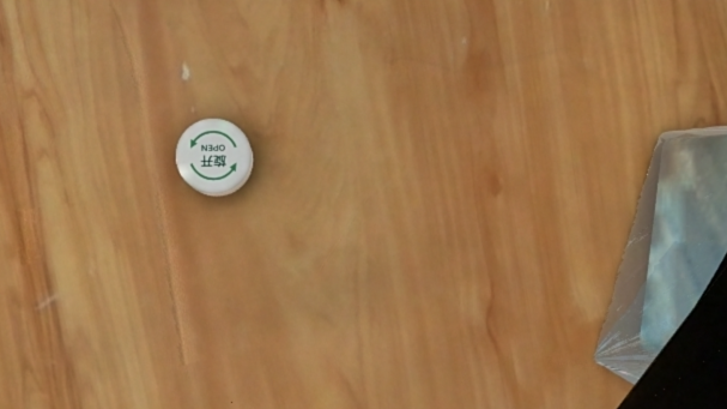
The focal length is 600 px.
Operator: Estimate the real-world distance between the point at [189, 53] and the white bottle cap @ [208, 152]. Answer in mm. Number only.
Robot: 47
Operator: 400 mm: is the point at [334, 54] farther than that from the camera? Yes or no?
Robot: No
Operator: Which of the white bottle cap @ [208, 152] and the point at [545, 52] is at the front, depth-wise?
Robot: white bottle cap @ [208, 152]
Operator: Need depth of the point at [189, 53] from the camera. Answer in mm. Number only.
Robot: 249
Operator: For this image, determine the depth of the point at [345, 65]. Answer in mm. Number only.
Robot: 260
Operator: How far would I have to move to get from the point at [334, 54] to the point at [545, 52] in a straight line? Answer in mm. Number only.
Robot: 93
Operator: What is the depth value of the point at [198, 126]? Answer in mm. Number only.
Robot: 233
